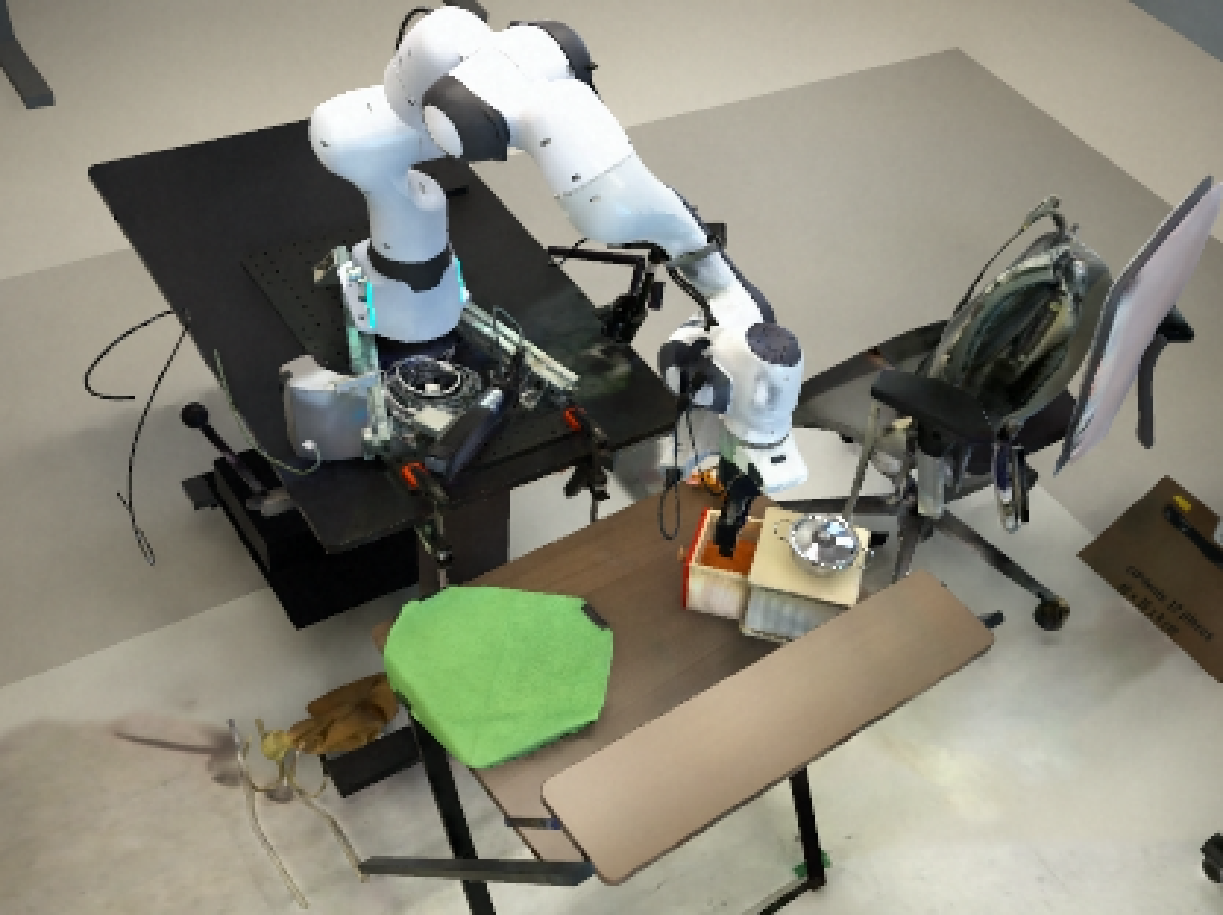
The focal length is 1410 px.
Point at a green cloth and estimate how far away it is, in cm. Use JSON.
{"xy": [517, 699], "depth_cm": 183.4}
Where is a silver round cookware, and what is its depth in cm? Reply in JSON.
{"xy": [840, 549], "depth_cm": 190.6}
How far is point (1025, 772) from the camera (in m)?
2.758
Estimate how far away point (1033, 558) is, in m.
3.165
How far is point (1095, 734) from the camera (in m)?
2.849
